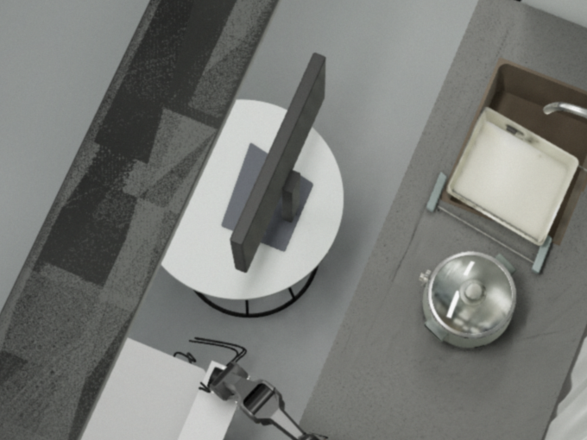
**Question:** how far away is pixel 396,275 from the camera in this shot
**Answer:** 4.63 m

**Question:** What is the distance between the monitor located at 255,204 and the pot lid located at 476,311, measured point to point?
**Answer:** 0.69 m

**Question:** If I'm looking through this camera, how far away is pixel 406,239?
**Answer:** 4.66 m

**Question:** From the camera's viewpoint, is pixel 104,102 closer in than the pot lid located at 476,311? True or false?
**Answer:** true

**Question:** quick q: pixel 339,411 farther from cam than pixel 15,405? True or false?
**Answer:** true

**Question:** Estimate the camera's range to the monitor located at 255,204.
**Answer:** 4.19 m

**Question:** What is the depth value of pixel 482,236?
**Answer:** 4.65 m

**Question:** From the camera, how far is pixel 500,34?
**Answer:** 4.80 m

